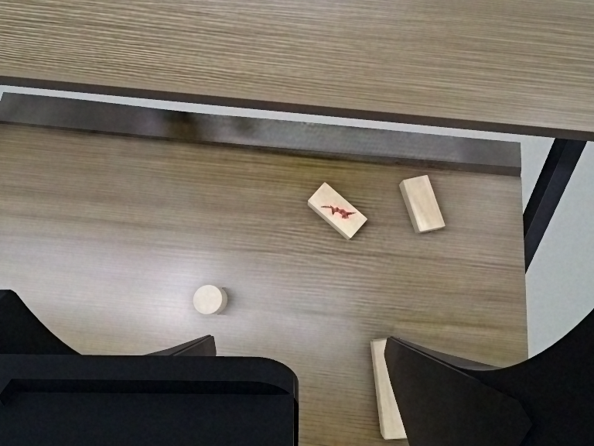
The estimated depth of the spot at (95, 202) from the camera is 41.2 centimeters.
Measured from the camera, the light wooden cylinder @ (209, 303) is 35.8 centimeters away.
Of the two, the spot at (428, 46) and the spot at (95, 279), the farther is the spot at (95, 279).
From where the picture was taken, the plain wooden block @ (419, 199) is about 40.2 centimeters away.
Relative to the camera, the spot at (421, 162) sits at a depth of 42.8 centimeters.
Looking through the camera, the spot at (159, 142) is about 43.0 centimeters away.
Depth comparison of the spot at (479, 111) and the spot at (414, 158): the farther is the spot at (414, 158).
